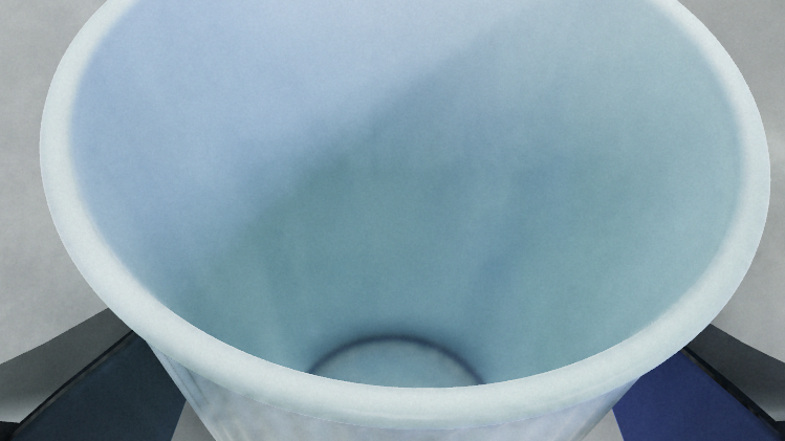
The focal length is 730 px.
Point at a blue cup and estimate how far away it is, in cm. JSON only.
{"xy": [324, 195], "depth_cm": 14.6}
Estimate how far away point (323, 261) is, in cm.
15.8
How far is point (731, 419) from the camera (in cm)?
8.9
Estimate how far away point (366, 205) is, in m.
0.152
